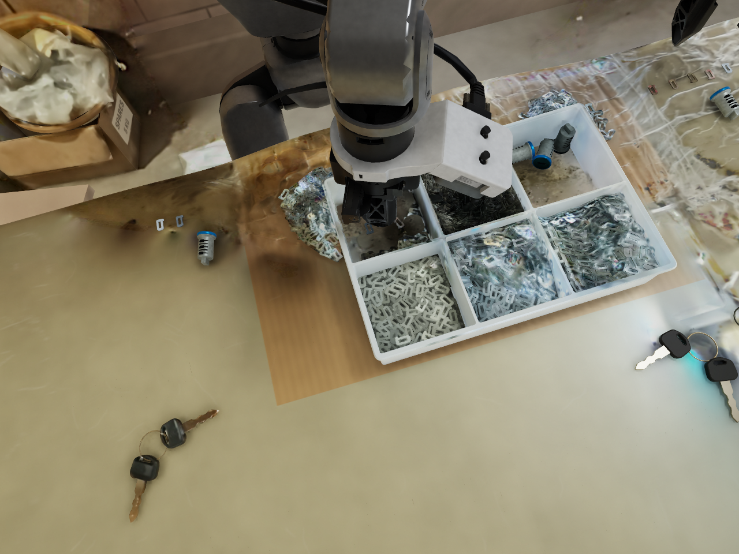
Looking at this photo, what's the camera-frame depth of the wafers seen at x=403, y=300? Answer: 15.5 inches.
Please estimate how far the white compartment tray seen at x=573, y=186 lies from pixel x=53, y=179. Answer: Around 69.2 inches, point to point.
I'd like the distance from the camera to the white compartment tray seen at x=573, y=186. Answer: I'd say 17.2 inches.
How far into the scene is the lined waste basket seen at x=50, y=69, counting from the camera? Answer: 56.0 inches, roughly.
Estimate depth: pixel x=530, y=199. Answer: Its depth is about 17.1 inches.
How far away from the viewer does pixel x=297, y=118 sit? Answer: The camera is 65.7 inches from pixel x=297, y=118.
